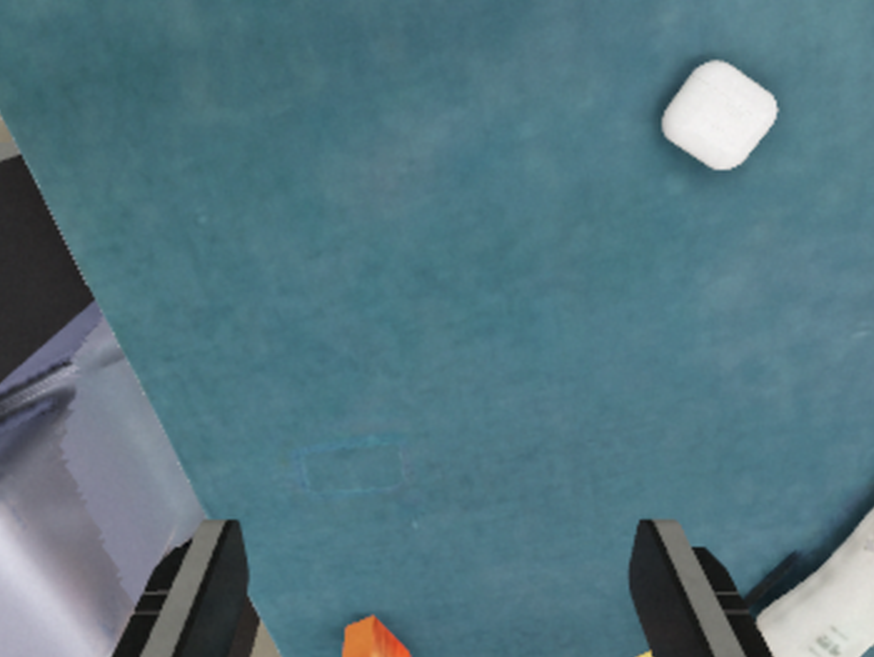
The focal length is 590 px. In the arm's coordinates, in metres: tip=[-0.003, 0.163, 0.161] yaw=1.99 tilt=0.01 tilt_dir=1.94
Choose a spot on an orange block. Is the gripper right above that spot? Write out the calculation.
Orange block: pixel (370, 638)
Spot straight below the gripper: (427, 209)
Gap right in the image ≈ -0.048 m
Gap up in the image ≈ -0.363 m
Image right, in the arm's axes = (cos(yaw), sin(yaw)) = (cos(1.99), sin(1.99)) = (-0.407, 0.913)
Image up, in the arm's axes = (-sin(yaw), cos(yaw)) = (-0.913, -0.407)
Move = gap right · image right + gap up · image up = -0.048 · (-0.407, 0.913) + (-0.363) · (-0.913, -0.407) = (0.351, 0.104) m
New position = tip + move = (-0.003, 0.163) + (0.351, 0.104) = (0.348, 0.267) m
Distance to move = √(0.351² + 0.104²) = 0.366 m
Lined up (within 0.02 m)? 0.366 ≥ 0.02, so no
